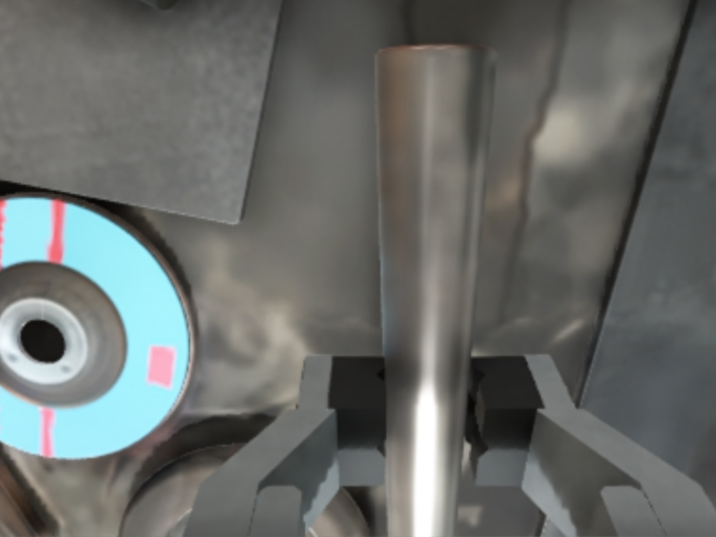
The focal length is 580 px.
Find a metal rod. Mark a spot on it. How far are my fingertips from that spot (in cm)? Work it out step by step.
Where the fingertips would meet: at (424, 379), depth ≈ 11.3 cm
Metal rod: at (419, 343), depth ≈ 9.7 cm
Ahead = object depth − fingertip depth = 9.7 − 11.3 = -1.6 cm
Right of the fingertips ≈ -0.2 cm
Down from the fingertips ≈ -0.8 cm
Distance = √(ahead² + right² + down²) = √((-1.6)² + (-0.2)² + (-0.8)²) = 1.8 cm
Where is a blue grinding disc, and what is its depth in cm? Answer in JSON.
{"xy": [42, 259], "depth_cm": 17.0}
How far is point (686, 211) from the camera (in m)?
0.17
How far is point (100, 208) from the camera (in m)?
0.17
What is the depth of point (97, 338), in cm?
17.5
